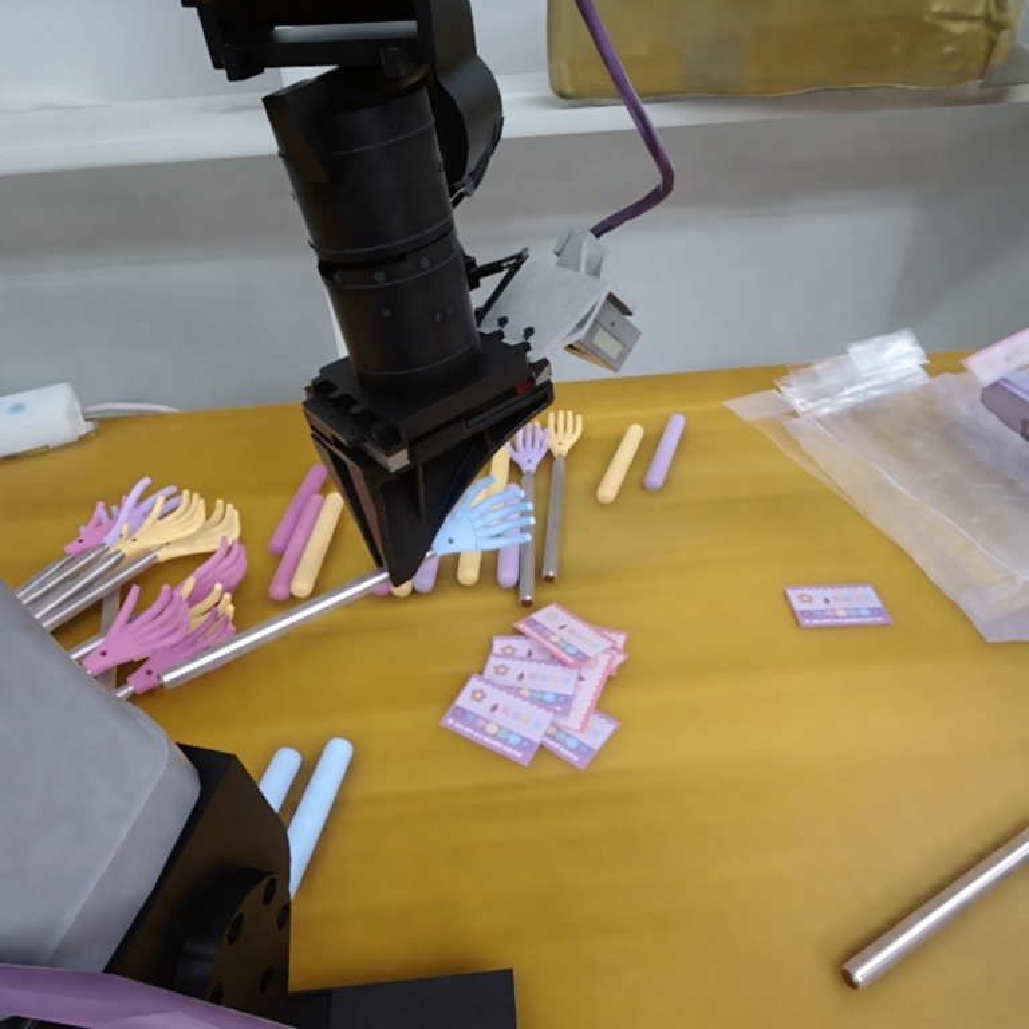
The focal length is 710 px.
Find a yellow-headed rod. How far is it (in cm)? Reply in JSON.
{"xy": [174, 524], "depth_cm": 48.9}
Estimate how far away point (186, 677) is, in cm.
31.4
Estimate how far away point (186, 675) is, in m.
0.314
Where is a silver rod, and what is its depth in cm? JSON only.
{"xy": [883, 947], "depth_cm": 27.2}
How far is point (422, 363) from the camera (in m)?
0.289
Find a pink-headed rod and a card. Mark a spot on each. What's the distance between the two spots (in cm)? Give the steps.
Pink-headed rod: pixel (123, 637), depth: about 39.9 cm
Card: pixel (516, 675), depth: about 39.2 cm
Offset across the image: about 22.0 cm
Depth offset = 39.9 - 39.2 = 0.7 cm
Total distance = sqrt(offset across the image^2 + depth offset^2) = sqrt(22.0^2 + 0.7^2) = 22.0 cm
